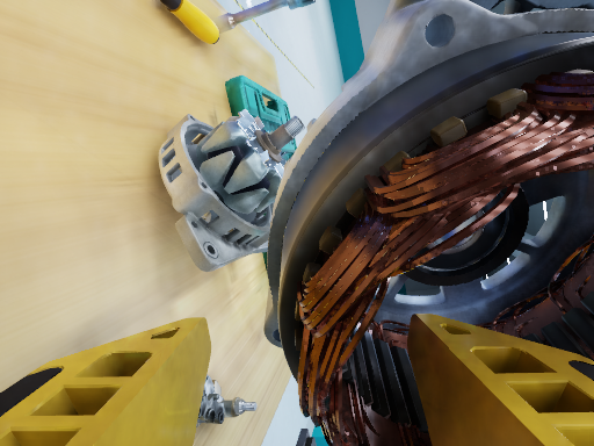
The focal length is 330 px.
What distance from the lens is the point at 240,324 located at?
1.376 feet

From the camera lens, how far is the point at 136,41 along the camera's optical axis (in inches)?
12.55

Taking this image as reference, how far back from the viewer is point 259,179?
294 mm

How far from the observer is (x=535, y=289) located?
143mm

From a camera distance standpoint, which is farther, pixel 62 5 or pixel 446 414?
pixel 62 5

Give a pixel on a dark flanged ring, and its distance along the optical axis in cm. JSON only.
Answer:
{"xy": [273, 153], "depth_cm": 31.7}

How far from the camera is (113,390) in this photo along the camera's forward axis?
0.062m

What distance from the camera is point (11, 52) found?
0.669 ft

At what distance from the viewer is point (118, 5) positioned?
30.4 centimetres

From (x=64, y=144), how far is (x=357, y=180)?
241mm

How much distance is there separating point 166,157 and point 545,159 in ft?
0.979

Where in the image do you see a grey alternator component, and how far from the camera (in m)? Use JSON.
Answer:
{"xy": [203, 188], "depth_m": 0.272}

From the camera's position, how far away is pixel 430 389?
8.3cm

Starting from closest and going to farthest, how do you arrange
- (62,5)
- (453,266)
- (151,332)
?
(151,332) < (453,266) < (62,5)

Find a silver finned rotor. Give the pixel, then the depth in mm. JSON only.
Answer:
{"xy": [256, 123], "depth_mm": 342}

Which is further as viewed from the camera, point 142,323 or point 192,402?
point 142,323

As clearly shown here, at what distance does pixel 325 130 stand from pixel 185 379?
2.72 inches

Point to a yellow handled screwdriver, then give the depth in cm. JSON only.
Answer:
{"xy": [187, 12], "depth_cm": 37.9}

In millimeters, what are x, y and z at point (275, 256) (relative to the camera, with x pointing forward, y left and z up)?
(99, 6, -10)

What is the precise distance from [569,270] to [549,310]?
2.1 cm

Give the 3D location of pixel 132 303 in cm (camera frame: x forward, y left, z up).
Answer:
(26.1, 12.8, -6.3)
